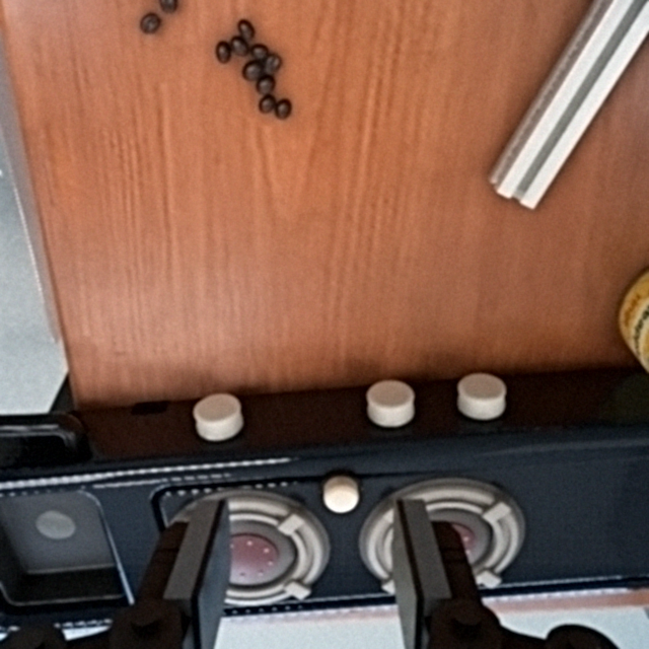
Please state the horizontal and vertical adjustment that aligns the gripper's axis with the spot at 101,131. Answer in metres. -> left by 0.103 metres / up by 0.084 metres
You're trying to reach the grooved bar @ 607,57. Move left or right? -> right
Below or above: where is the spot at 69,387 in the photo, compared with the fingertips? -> above
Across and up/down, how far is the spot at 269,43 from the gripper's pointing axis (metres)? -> left by 0.022 metres / up by 0.122 metres
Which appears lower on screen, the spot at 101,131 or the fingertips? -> the fingertips
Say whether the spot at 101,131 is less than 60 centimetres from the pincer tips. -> yes
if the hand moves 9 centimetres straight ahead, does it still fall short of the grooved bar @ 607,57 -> yes
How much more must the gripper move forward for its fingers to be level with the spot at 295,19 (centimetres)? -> 20.1 centimetres
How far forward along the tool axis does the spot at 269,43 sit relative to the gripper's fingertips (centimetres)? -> 20.3 centimetres
